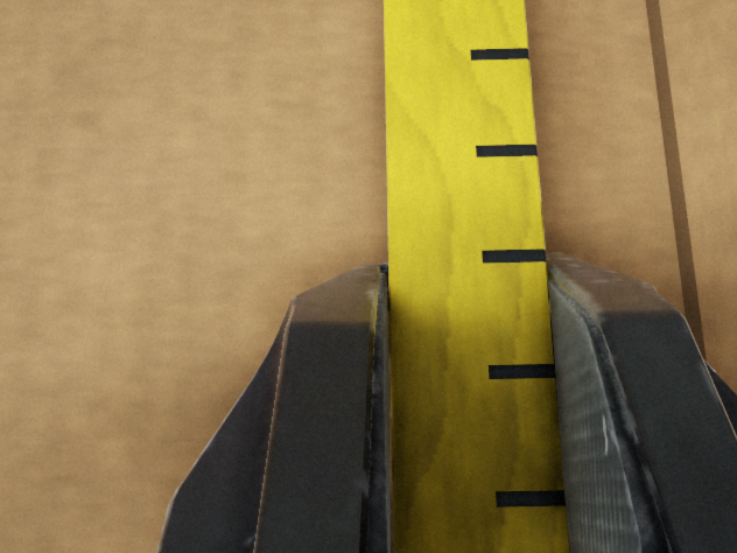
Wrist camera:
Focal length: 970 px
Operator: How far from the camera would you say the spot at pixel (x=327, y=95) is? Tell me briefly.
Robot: Roughly 13.1 cm.
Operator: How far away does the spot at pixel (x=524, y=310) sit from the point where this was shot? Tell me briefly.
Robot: Estimated at 9.6 cm.
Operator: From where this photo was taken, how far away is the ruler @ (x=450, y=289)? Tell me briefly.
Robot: Roughly 9.7 cm from the viewpoint.
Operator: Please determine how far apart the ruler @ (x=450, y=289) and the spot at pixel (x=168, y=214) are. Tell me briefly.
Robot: Around 4.6 cm.
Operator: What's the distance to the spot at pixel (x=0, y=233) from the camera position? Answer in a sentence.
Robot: It's 12.5 cm away.
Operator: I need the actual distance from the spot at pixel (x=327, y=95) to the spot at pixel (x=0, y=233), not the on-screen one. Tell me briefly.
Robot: Looks like 4.6 cm.
